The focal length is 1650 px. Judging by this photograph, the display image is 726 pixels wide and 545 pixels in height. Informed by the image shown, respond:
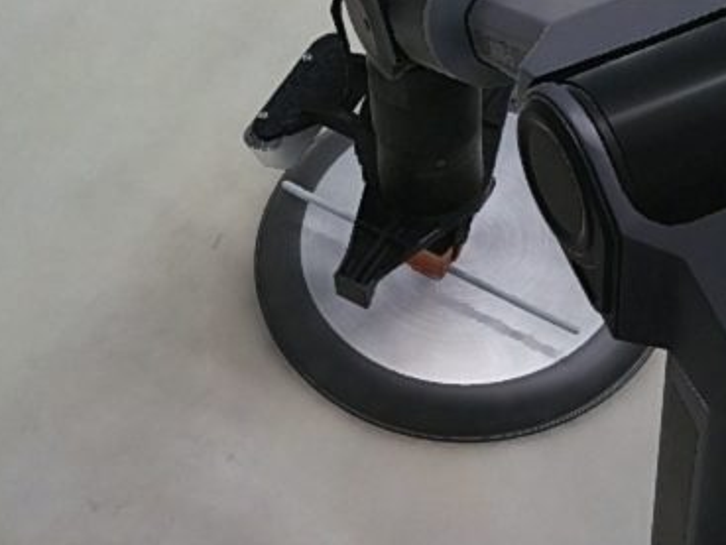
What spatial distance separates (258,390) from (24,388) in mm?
143

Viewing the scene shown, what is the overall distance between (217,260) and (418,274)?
0.129 meters

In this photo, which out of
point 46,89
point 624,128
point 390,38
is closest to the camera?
point 624,128

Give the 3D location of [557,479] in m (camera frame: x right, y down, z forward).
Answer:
(0.110, 0.117, 0.943)

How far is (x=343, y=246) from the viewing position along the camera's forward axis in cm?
101.3

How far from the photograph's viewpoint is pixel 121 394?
0.986 meters

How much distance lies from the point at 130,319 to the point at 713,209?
534 millimetres

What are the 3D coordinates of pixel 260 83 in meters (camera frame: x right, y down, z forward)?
(-0.068, -0.126, 1.106)

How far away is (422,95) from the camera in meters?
0.802

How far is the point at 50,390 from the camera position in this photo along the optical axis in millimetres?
990

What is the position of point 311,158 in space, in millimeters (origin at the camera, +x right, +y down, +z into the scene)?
(-33, -73, 1054)

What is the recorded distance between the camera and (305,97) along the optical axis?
88.6 cm

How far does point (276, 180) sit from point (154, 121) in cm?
9.7

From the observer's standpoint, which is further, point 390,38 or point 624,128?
point 390,38

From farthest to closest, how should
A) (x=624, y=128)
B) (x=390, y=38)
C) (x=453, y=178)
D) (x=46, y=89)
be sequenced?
(x=46, y=89)
(x=453, y=178)
(x=390, y=38)
(x=624, y=128)

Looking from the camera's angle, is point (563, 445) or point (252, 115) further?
point (252, 115)

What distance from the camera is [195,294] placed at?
1.021 m

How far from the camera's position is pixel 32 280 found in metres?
1.033

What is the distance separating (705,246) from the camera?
1.737 feet

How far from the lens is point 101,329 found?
1011 mm

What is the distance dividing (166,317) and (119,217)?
84 millimetres

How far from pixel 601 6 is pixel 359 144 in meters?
0.295

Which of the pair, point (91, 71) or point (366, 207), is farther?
point (91, 71)
